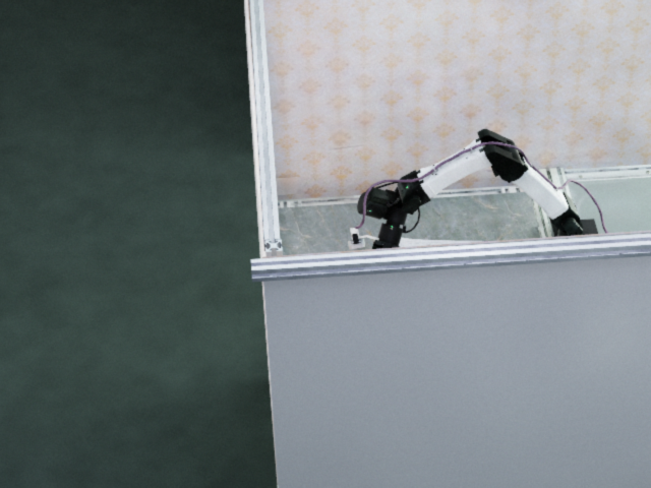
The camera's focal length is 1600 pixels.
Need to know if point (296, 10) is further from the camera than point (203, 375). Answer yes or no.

no

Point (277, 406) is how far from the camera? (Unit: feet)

10.3 feet

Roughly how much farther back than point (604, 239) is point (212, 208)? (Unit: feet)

8.6 feet

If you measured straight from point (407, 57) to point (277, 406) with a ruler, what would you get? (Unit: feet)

4.3 feet

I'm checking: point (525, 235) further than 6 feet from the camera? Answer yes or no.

yes

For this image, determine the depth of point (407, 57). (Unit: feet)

13.6 feet

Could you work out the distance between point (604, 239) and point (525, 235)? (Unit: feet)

4.5 feet

